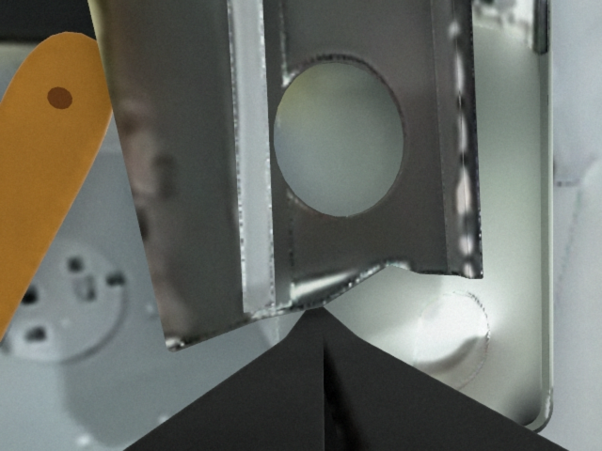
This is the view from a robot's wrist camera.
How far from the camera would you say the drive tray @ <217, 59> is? Somewhere near 7.9cm.
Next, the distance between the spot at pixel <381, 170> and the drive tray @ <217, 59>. Looks like 5.6cm.
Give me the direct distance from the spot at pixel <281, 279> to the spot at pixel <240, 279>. I get 1.0cm.
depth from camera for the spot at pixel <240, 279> 8.5cm, roughly.
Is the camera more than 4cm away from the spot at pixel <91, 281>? Yes.
